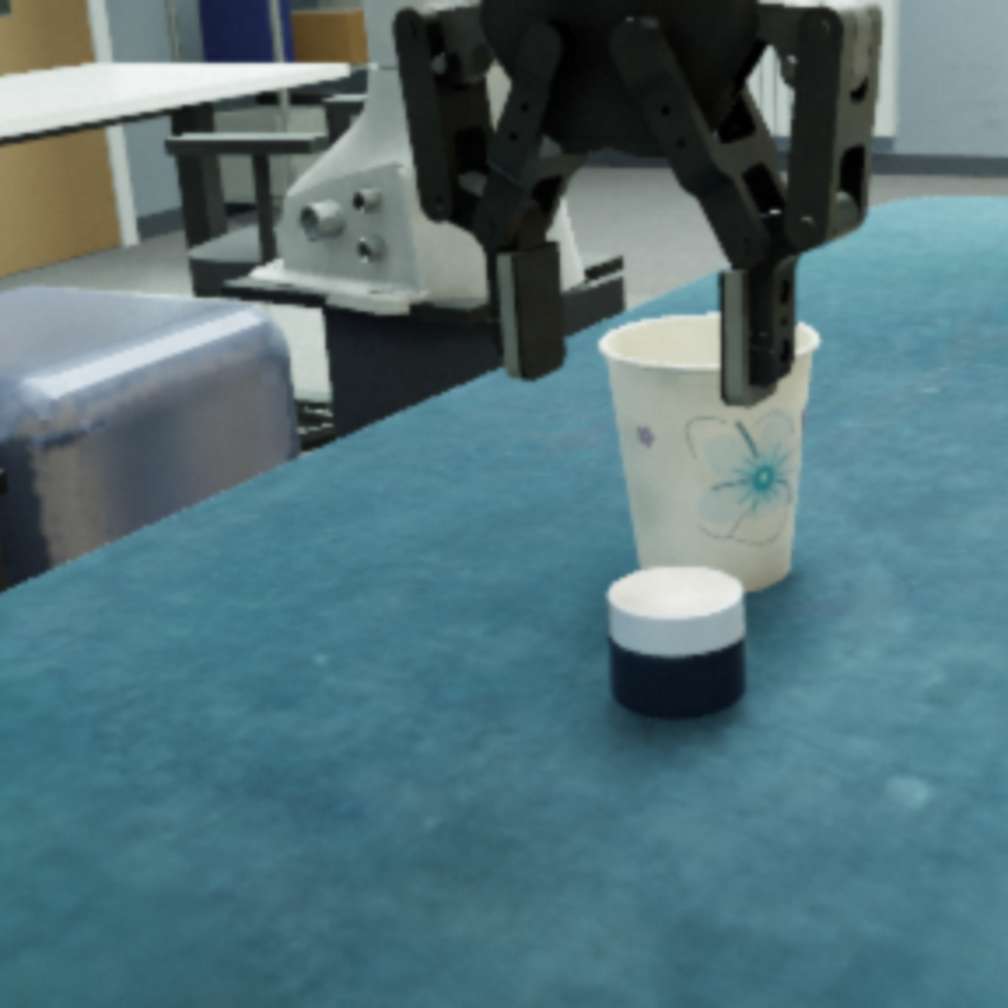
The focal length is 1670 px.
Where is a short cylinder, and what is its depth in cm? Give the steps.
Position in the image: (659, 684)
Edge pixels: (609, 680), (748, 669)
Size in the image = √((748 - 609)² + (680 - 669)²) = 139 px
Real size ≈ 4.1 cm
Distance from the camera = focal length × real size / size in the image = 1670 × 4.1 / 139 = 49.3 cm
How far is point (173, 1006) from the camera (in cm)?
36.9
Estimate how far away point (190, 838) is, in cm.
43.7
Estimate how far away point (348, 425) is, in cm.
108.6
